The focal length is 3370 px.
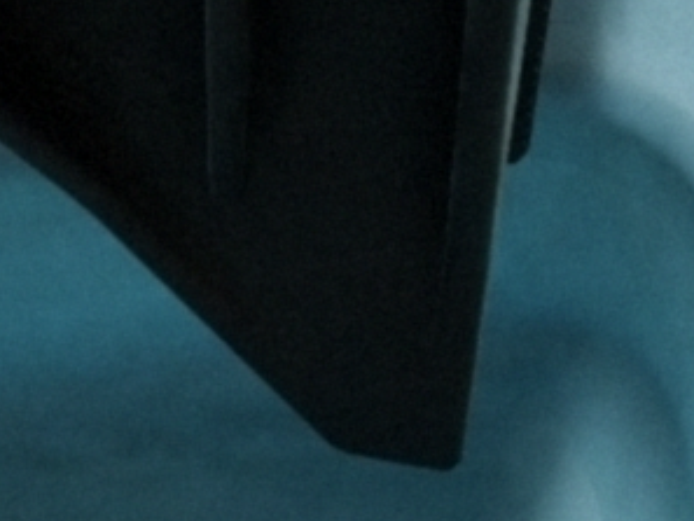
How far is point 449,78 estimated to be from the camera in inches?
11.21

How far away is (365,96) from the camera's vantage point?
288mm

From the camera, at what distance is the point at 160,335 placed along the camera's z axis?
1.346ft

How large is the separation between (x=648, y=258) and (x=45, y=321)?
0.07 meters

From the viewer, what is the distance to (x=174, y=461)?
1.373 feet

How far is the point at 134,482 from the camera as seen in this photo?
417 millimetres

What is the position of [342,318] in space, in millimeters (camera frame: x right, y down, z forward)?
(0, 5, 304)

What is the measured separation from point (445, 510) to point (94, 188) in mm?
130

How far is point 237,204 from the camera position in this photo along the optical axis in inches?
11.71

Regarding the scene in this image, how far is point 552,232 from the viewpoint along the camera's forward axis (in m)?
0.40

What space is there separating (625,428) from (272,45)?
5.63 inches

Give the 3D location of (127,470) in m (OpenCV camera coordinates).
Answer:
(-0.027, 0.026, 0.418)

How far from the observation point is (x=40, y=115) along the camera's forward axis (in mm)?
292

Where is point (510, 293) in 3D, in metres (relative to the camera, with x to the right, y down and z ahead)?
(0.020, 0.004, 0.414)

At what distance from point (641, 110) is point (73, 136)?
0.317ft

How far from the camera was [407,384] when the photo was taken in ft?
1.01
